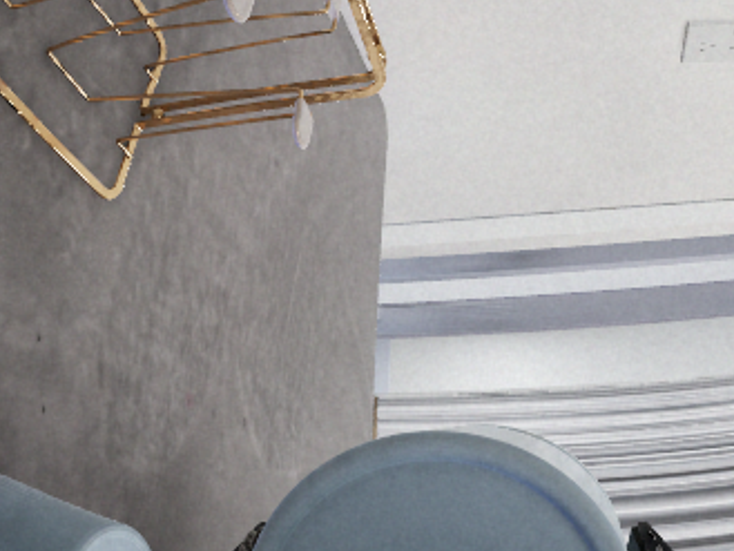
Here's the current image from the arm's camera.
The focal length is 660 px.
closer to camera (the spot at (670,3) vs the spot at (18,527))	The spot at (18,527).
the spot at (226,523) ↔ the spot at (670,3) distance	78 cm.
farther from lens, the spot at (380,465) or the spot at (119,382)	The spot at (119,382).
dist the spot at (380,465) to the spot at (119,382)	34 cm.
the spot at (18,527) to the spot at (474,3) dist	77 cm.
camera depth of the spot at (474,3)	79 cm.
the spot at (143,329) z distance from camera	42 cm.
